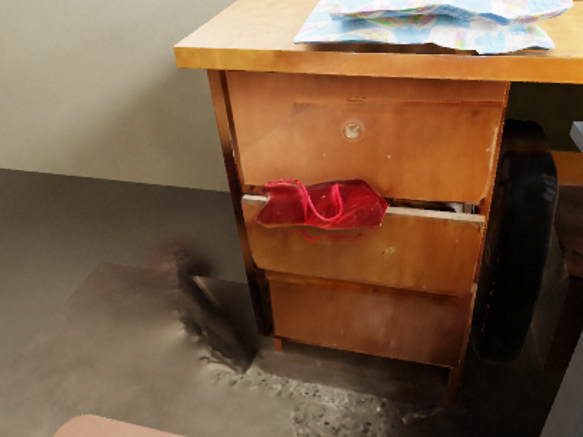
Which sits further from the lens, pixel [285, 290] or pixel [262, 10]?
Pixel [285, 290] is further away.

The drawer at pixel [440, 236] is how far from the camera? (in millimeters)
It's roughly 715mm from the lens.

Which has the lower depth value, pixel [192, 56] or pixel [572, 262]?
It looks like pixel [192, 56] is nearer.

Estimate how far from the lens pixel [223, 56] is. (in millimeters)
That's 624mm.

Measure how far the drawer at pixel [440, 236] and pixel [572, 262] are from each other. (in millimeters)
Somewhere around 369mm.

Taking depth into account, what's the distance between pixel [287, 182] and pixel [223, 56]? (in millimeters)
Around 204mm, point to point.

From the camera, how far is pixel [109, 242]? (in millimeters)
1531mm, roughly.

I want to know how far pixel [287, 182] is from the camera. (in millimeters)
Maybe 741mm.

